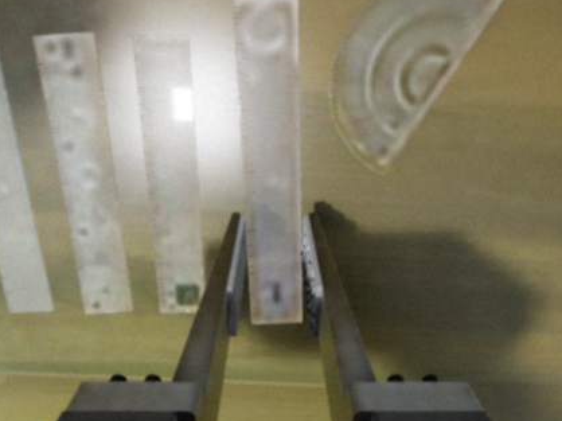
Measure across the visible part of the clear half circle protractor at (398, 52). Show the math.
Real size ≈ 5.9 cm
Opposite edges: (351, 20), (446, 84)
Size in the image = √((446 - 351)² + (84 - 20)²) = 115 px
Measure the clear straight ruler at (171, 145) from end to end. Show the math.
Real size ≈ 15.8 cm
Opposite edges: (160, 35), (188, 313)
Size in the image = √((188 - 160)² + (313 - 35)²) = 279 px
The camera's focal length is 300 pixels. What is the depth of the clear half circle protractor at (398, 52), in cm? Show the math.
Depth = focal length × real size / size in the image = 300 × 5.9 / 115 = 15.4 cm
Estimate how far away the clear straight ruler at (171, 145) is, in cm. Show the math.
Depth = focal length × real size / size in the image = 300 × 15.8 / 279 = 17.0 cm
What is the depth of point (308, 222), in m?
0.139
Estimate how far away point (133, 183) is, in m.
0.170
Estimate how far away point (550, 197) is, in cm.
17.4
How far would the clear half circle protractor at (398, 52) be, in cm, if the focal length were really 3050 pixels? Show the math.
Depth = focal length × real size / size in the image = 3050 × 5.9 / 115 = 156.5 cm
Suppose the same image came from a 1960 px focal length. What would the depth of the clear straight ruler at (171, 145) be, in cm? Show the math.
Depth = focal length × real size / size in the image = 1960 × 15.8 / 279 = 111.0 cm
